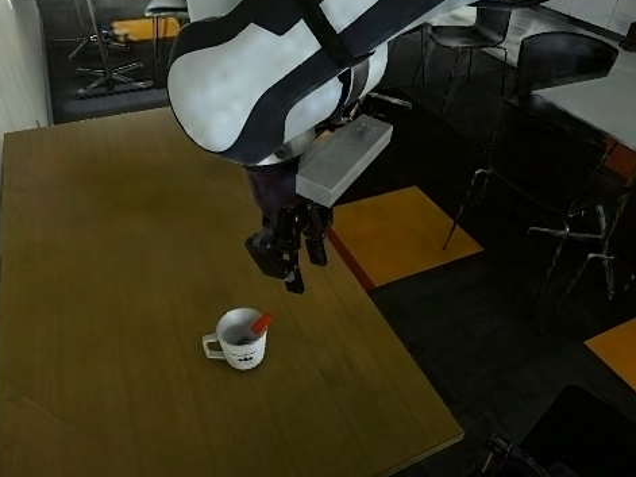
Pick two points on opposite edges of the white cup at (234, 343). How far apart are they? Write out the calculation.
True size: about 11.1 cm
Edges: (234, 309), (234, 367)
Apparent size = 367 - 309 = 58 px
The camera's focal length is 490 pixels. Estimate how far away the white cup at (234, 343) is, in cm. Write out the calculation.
Distance = focal length * true size / apparent size = 490 * 11.1 / 58 = 93.8 cm
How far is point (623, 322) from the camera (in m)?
2.081
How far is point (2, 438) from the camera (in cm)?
84.5
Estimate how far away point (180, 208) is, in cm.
135.4
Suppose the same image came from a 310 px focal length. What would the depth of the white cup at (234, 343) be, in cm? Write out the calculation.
Distance = focal length * true size / apparent size = 310 * 11.1 / 58 = 59.3 cm
